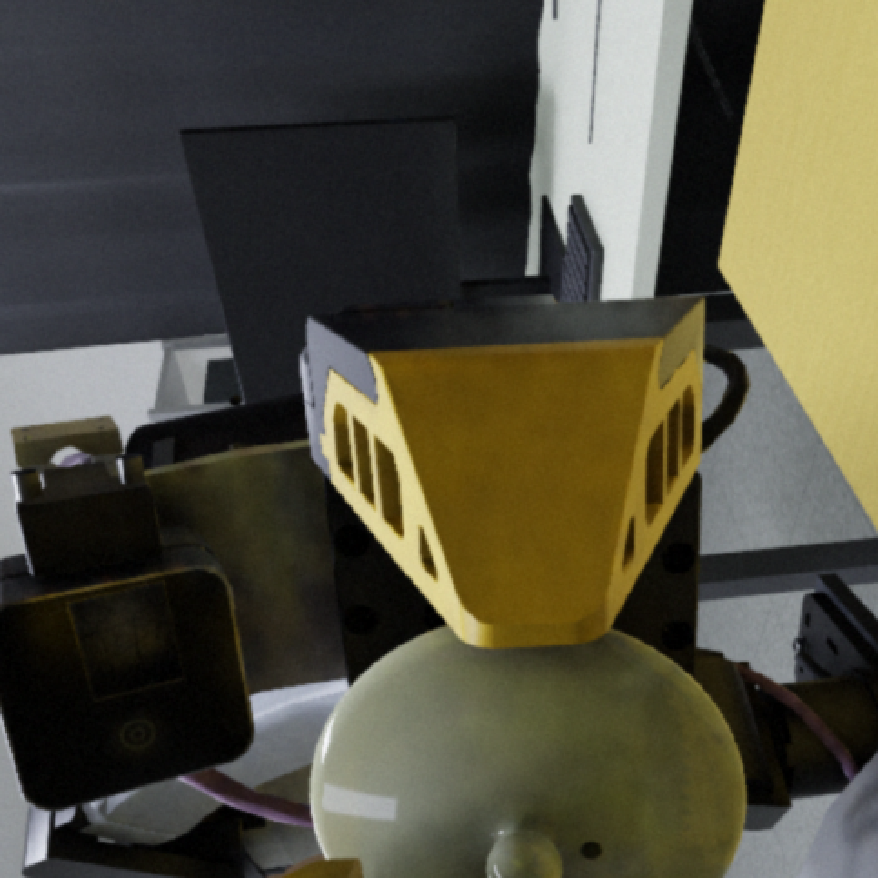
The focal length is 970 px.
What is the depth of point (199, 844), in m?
0.443
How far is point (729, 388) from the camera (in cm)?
23.2
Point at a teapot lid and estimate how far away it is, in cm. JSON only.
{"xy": [546, 869], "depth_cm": 10.5}
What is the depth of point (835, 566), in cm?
173.4
